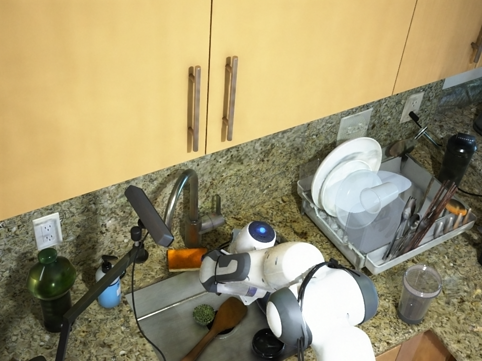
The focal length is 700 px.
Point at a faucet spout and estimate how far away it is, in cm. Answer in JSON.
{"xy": [193, 192], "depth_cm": 194.1}
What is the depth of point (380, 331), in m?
1.919
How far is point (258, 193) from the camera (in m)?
2.203
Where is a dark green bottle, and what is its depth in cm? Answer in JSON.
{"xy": [56, 286], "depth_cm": 170.4}
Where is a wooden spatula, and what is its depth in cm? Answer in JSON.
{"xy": [231, 311], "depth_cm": 211.7}
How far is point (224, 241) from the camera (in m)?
2.118
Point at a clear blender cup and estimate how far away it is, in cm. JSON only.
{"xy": [413, 305], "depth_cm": 187.7}
